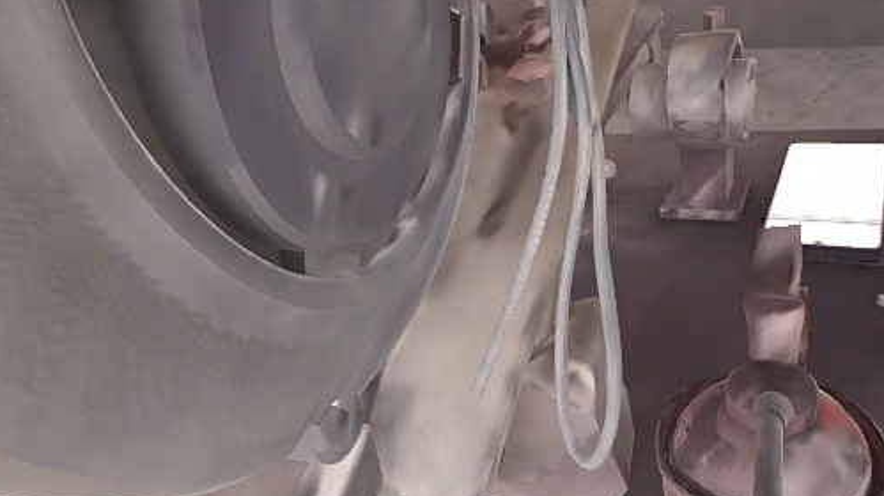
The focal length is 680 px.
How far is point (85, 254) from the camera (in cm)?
8.9
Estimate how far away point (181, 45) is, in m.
0.09
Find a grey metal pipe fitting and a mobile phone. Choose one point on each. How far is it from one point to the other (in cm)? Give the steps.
Grey metal pipe fitting: pixel (695, 123), depth ≈ 44.3 cm
Mobile phone: pixel (821, 188), depth ≈ 48.4 cm
Gap in the image plane ≈ 10.7 cm
Depth gap = 48.4 − 44.3 = 4.1 cm
Total distance = √(gap in the image plane² + depth gap²) = √(10.7² + 4.1²) = 11.5 cm
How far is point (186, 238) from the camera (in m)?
0.10
